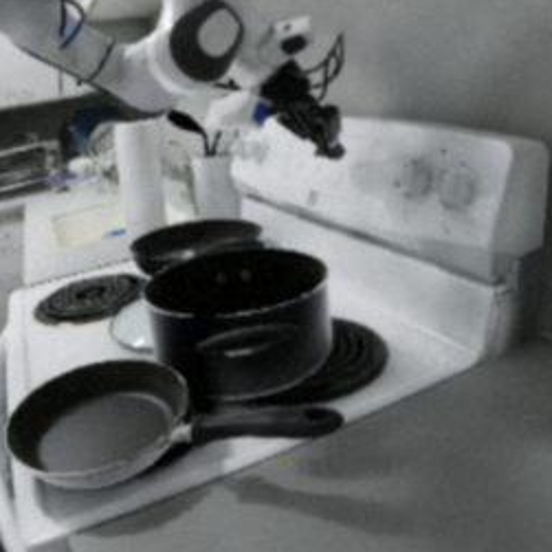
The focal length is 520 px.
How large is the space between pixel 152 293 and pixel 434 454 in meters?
0.384

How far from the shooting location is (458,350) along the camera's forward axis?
2.022ft

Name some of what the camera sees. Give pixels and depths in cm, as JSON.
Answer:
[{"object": "silver toaster oven", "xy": [51, 157], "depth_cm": 232.3}, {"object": "black pot", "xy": [278, 335], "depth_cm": 47.4}, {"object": "stove knob", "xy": [449, 192], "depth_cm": 57.6}, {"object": "paper towel roll", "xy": [135, 174], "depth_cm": 117.4}, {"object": "small black frying pan", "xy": [71, 427], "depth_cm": 52.9}]

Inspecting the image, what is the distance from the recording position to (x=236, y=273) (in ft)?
2.395

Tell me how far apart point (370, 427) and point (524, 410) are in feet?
0.553

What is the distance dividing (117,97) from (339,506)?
532 millimetres

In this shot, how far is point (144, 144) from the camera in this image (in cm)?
116.0

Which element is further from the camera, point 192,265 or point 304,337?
point 192,265

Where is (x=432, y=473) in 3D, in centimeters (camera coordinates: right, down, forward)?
(13.6, 17.8, 42.3)

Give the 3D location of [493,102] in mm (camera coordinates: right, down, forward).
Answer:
(290, -245, 638)

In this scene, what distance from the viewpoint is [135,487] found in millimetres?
456

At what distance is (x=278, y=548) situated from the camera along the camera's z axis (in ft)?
1.201

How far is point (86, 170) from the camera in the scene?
229.8 centimetres

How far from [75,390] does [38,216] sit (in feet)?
4.600

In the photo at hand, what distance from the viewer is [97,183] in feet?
6.636

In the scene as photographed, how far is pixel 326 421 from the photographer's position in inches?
15.20
